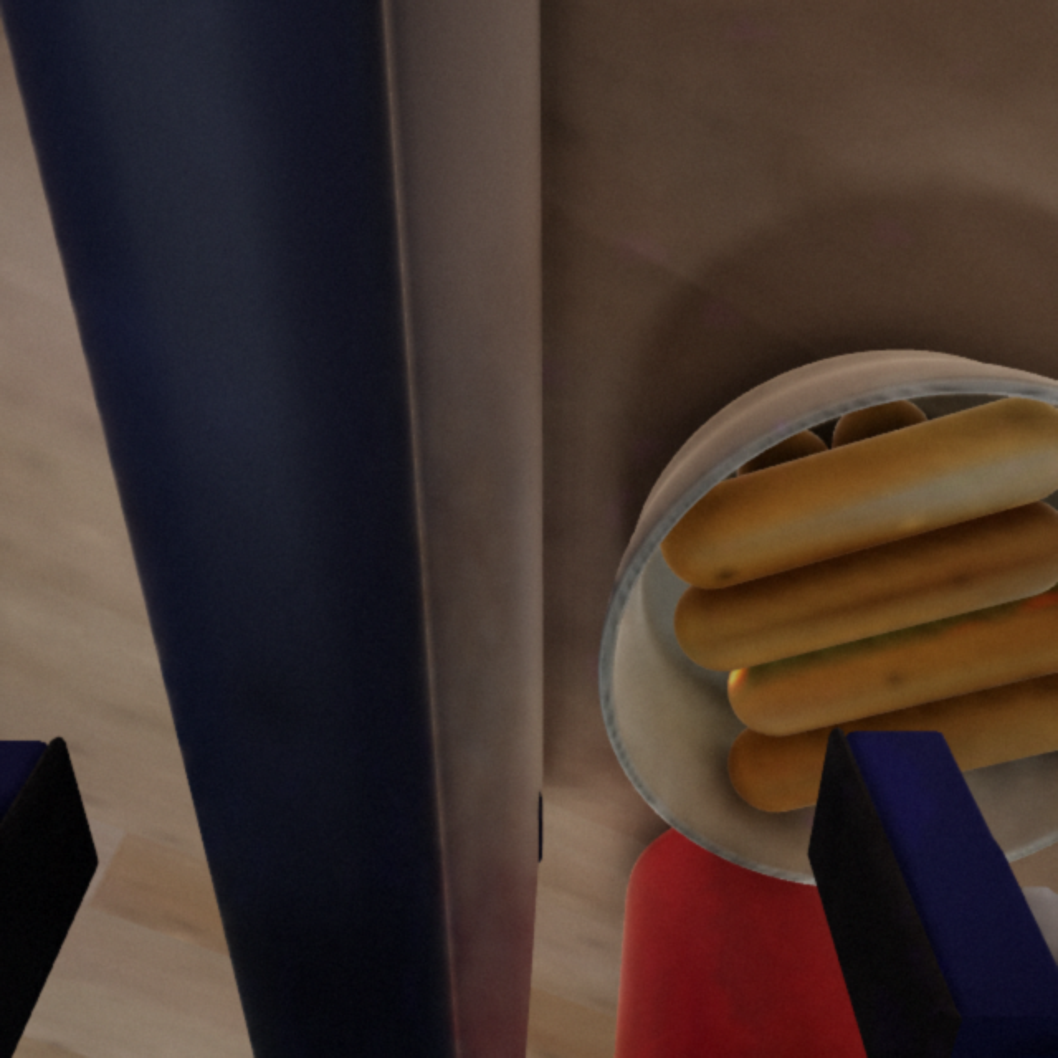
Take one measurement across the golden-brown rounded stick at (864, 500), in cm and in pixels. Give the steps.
Physical span ≈ 1.8 cm
Edge pixels: (849, 444), (877, 545)
Span in pixels = √((877 − 849)² + (545 − 444)²) = 105 px
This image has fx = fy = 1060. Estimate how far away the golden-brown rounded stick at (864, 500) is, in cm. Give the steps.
Distance from the camera = focal length × physical span ÷ span in pixels = 1060 × 1.8 ÷ 105 = 18.2 cm
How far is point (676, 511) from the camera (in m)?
0.175
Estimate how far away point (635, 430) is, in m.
0.223
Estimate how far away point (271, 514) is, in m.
0.066
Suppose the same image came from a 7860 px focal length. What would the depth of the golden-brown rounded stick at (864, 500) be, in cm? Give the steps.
Distance from the camera = focal length × physical span ÷ span in pixels = 7860 × 1.8 ÷ 105 = 134.7 cm
